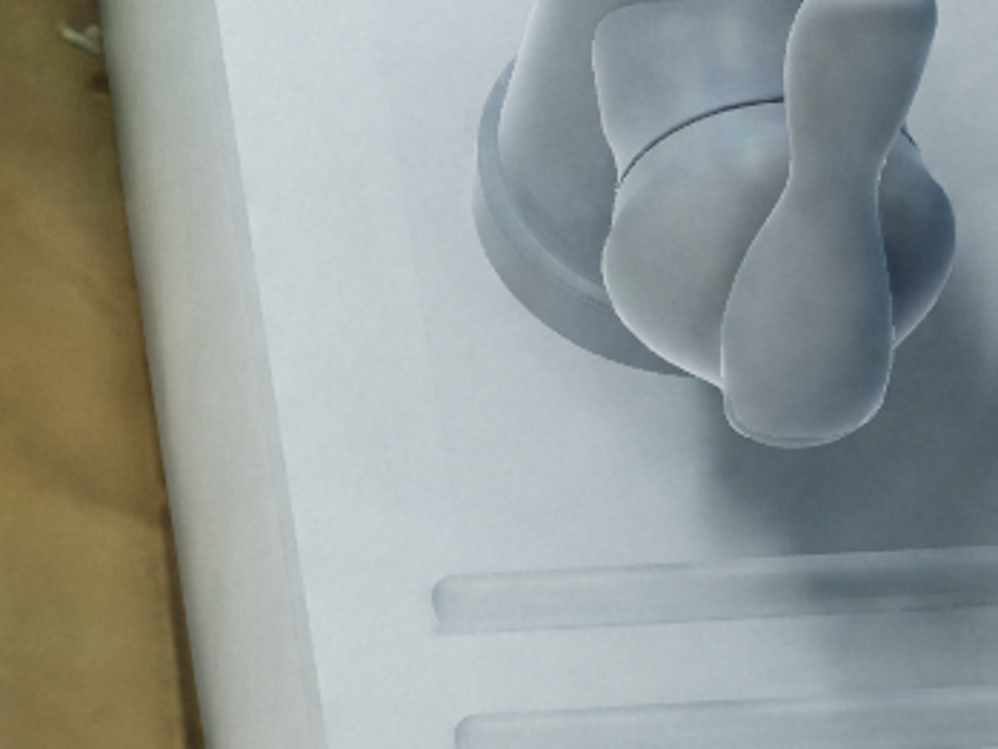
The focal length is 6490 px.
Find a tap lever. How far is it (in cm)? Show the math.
Position in the image: (704, 244)
Endpoints: (732, 108), (931, 308)
Size in the image = √((931 - 732)² + (308 - 108)²) = 282 px
True size ≈ 3.1 cm
Distance = focal length × true size / size in the image = 6490 × 3.1 / 282 = 71.3 cm
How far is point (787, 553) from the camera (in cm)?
72.4
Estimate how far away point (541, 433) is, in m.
0.733
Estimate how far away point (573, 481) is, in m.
0.729
